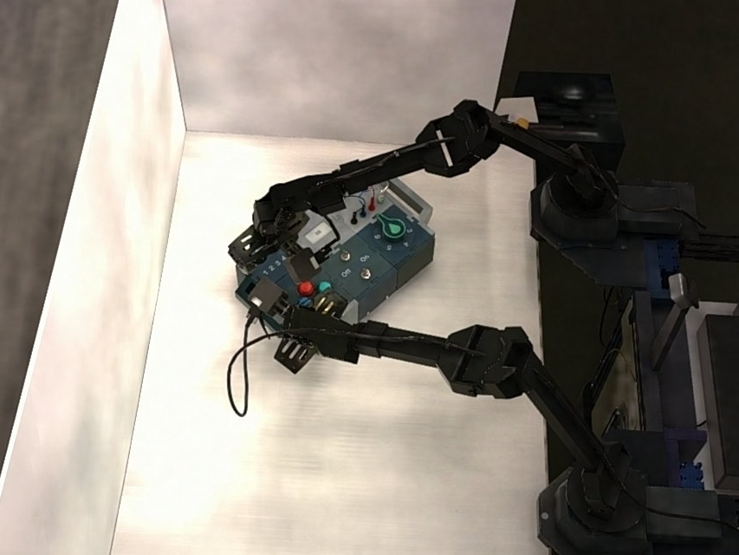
What's the distance to pixel x=299, y=380 from the camera position? Use m.
2.07 meters

Is it pixel x=223, y=526 or pixel x=617, y=419 that's closer to the camera?
pixel x=223, y=526

If I'm looking through this camera, how far away is pixel x=461, y=431? Use m.
2.03 meters

Distance, pixel x=299, y=430 to pixel x=510, y=238? Use m.
0.58 meters

Depth of pixel x=510, y=238 from the viewer? Use m.
2.24 meters

How far into the scene is pixel x=576, y=530, counting from the camera? Use m.
1.75 meters

How far away from the viewer does pixel x=299, y=430 sit? Use m.
2.02 meters

